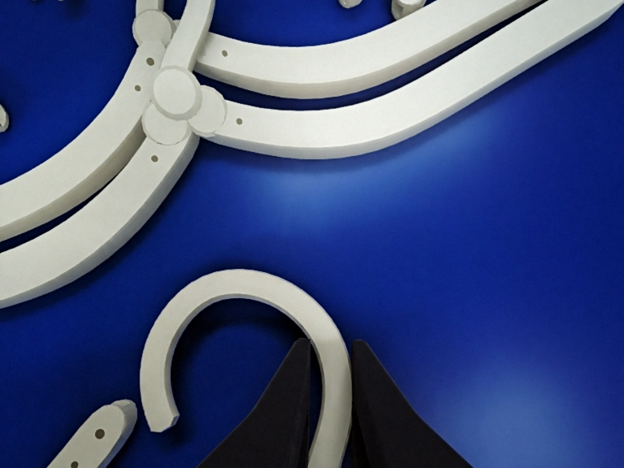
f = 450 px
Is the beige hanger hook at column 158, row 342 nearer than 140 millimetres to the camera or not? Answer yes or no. Yes.
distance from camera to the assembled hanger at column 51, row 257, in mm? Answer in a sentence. The assembled hanger at column 51, row 257 sits about 116 millimetres away.
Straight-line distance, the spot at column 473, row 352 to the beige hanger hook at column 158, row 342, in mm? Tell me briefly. 80 millimetres or so.
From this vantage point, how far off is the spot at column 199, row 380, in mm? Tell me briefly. Around 120 millimetres.
